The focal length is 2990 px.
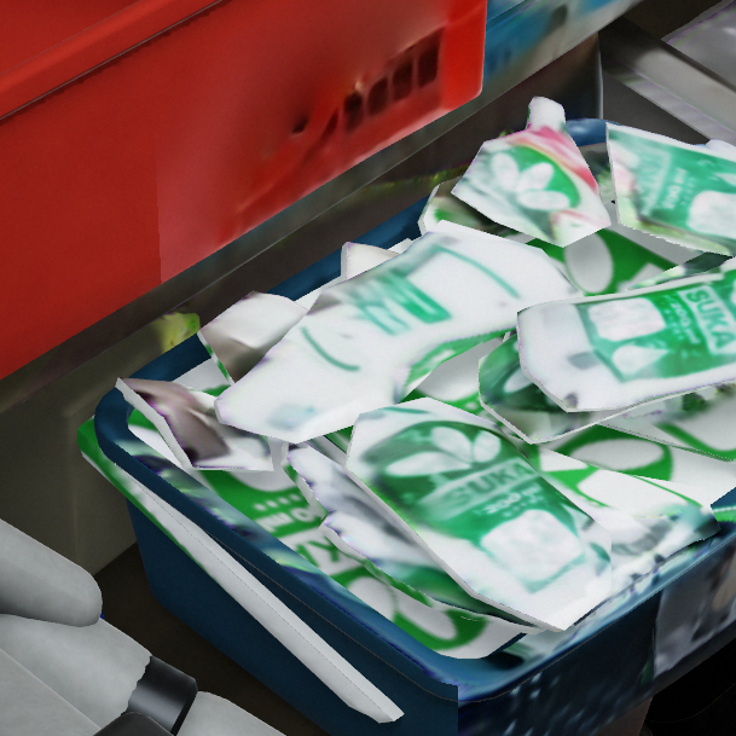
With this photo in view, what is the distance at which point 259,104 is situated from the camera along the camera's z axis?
1.236 metres

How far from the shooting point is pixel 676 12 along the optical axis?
6.495ft

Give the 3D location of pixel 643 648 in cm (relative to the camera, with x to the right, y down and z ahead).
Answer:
(12.3, 12.5, 133.9)

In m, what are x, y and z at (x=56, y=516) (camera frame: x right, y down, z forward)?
(-0.149, 0.071, 1.427)

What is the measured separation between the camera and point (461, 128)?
1.499 metres

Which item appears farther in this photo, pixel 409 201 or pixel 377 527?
pixel 409 201

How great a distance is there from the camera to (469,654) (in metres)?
1.320

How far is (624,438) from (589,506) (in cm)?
10.0

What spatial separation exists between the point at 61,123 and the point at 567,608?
290 mm

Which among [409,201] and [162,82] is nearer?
[162,82]

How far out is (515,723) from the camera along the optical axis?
4.227ft

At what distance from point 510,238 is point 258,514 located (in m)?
0.196

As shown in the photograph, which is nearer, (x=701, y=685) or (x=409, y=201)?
(x=409, y=201)

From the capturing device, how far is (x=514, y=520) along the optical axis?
127.0cm

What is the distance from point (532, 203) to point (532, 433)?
0.161 metres

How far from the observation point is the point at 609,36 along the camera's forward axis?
1596 millimetres

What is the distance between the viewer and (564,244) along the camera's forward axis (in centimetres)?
141.6
